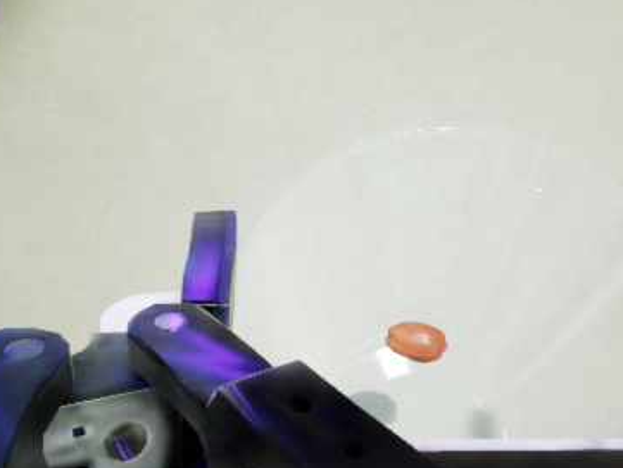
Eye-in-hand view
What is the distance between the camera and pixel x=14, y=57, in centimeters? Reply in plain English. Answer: The distance from the camera to pixel x=14, y=57 is 28cm.
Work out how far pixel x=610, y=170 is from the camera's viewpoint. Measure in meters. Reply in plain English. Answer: Along the camera's viewing axis, pixel x=610, y=170 is 0.29m out.
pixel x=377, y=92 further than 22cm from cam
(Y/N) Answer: Y
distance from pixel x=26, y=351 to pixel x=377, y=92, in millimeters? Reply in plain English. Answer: In the real scene, pixel x=26, y=351 and pixel x=377, y=92 are separated by 192mm, point to point.
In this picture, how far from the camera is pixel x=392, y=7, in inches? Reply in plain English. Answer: Pixel x=392, y=7 appears at a camera distance of 12in.
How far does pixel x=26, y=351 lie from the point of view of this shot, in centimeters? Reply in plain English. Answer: Along the camera's viewing axis, pixel x=26, y=351 is 11cm out.
